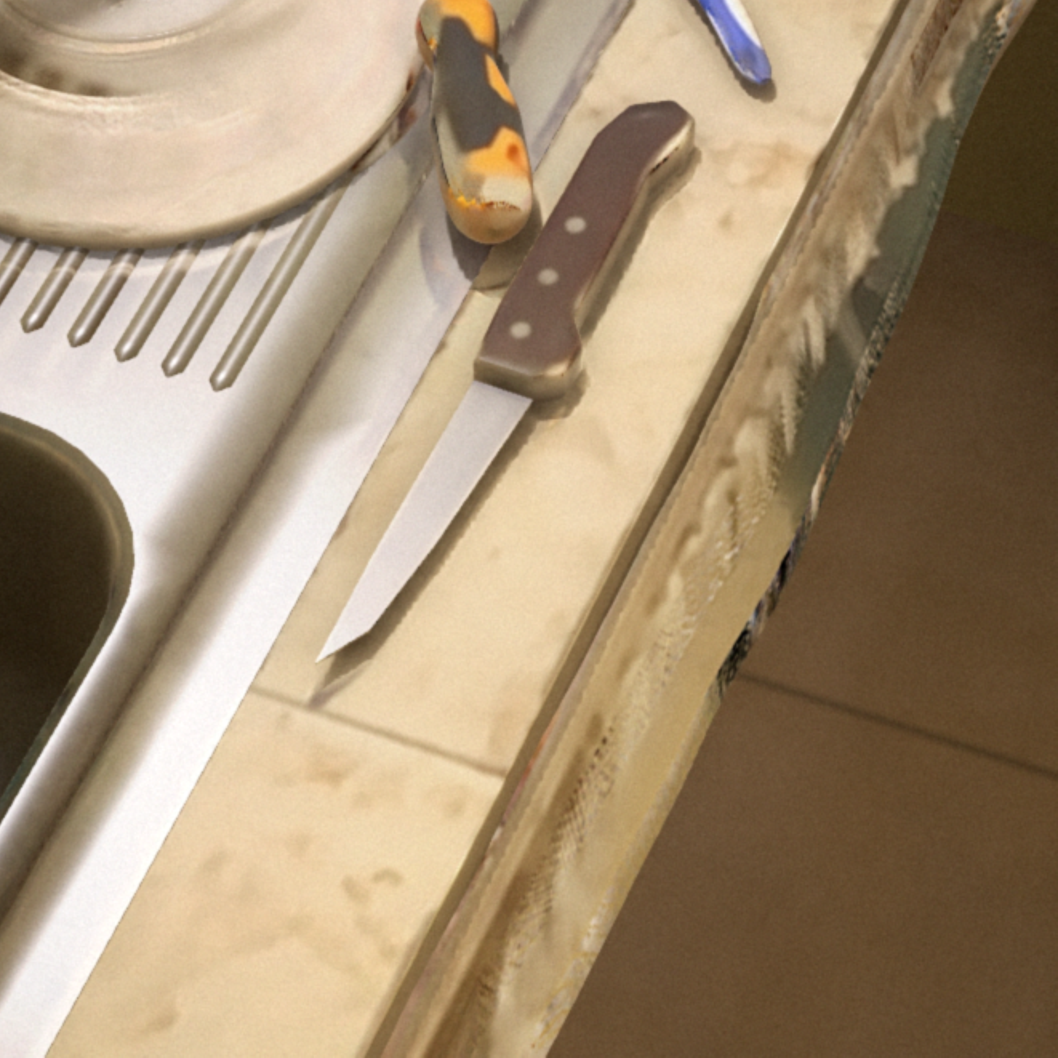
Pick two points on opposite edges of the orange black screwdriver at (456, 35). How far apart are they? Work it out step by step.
Actual size ≈ 3.0 cm
Endpoints: (418, 44), (499, 27)
Size in the image = √((499 − 418)² + (44 − 27)²) = 83 px
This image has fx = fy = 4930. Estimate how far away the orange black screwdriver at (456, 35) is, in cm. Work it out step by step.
Distance = focal length × actual size / size in the image = 4930 × 3.0 / 83 = 178.2 cm
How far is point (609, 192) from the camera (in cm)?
172.7
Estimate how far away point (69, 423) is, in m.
1.704
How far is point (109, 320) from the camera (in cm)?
173.4
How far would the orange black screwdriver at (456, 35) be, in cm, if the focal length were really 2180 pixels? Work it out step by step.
Distance = focal length × actual size / size in the image = 2180 × 3.0 / 83 = 78.8 cm
